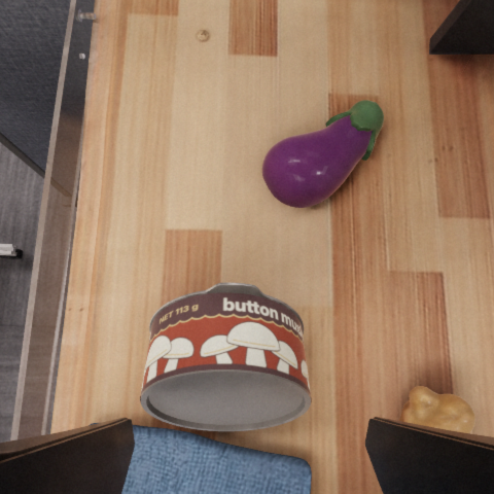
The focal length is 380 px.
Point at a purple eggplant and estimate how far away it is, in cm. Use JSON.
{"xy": [292, 169], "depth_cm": 19.5}
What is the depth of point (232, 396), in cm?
14.4
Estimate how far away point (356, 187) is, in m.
0.214
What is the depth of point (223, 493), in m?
0.174
